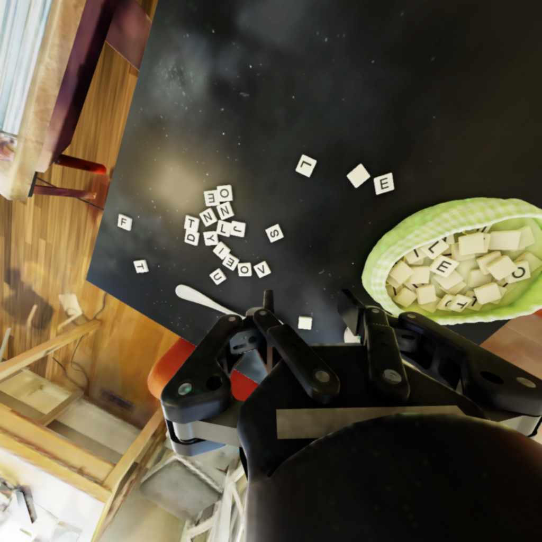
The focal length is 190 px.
<question>Range to the silver spoon at pixel <190, 294>?</question>
<answer>30.3 centimetres</answer>
<question>Range to pixel <521, 97>?</question>
<answer>18.9 centimetres</answer>
<question>Range to the tile at pixel <421, 274>?</question>
<answer>21.0 centimetres</answer>
<question>Range to pixel <508, 338>?</question>
<answer>45.1 centimetres</answer>
<question>Range to pixel <534, 498>?</question>
<answer>2.6 centimetres</answer>
